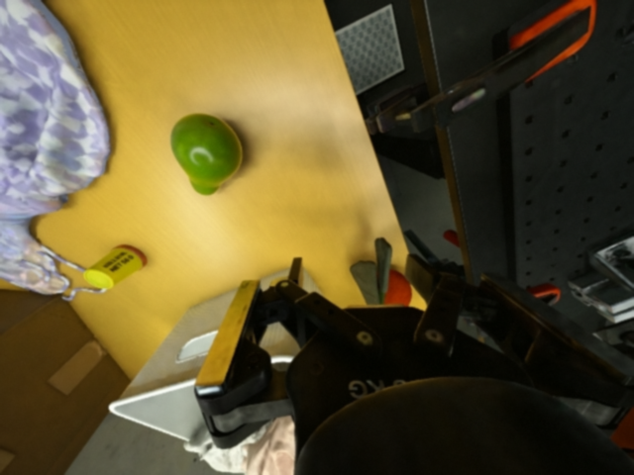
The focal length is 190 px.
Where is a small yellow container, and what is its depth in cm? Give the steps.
Position in the image: (114, 264)
Edge pixels: (104, 256), (120, 281)
Span in pixels = √((120 − 104)² + (281 − 256)²) = 30 px
Real span ≈ 4.5 cm
Distance = focal length × real span ÷ span in pixels = 190 × 4.5 ÷ 30 = 28.5 cm
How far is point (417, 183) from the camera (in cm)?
100.7
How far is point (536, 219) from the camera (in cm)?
18.7
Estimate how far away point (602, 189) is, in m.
0.172
